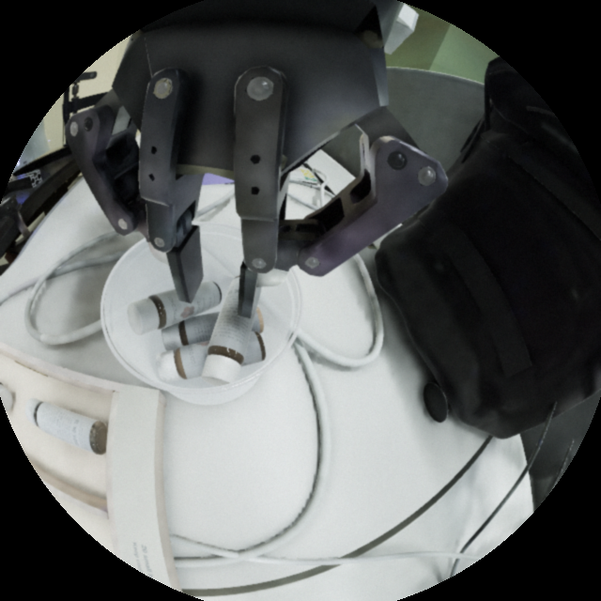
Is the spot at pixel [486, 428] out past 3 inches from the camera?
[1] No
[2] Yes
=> 2
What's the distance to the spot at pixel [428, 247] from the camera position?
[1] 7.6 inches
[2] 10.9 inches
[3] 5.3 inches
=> 1
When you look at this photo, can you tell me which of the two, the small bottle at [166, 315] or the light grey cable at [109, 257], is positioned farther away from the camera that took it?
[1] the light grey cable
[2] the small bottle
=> 1
